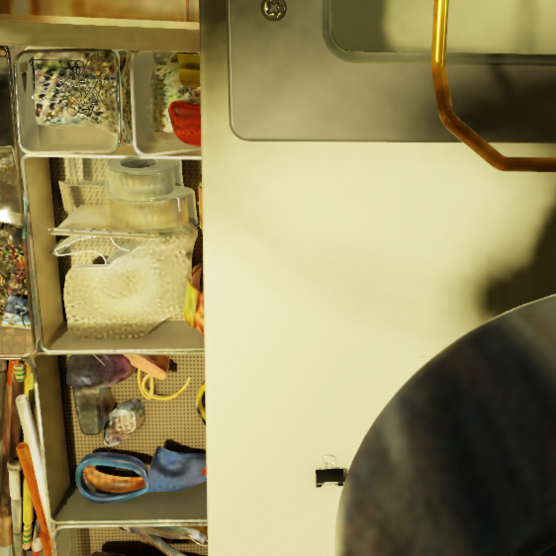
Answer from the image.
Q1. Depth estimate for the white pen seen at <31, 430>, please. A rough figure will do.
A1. about 54 centimetres

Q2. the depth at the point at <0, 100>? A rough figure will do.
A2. about 45 centimetres

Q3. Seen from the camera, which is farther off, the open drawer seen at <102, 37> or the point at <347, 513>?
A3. the open drawer seen at <102, 37>

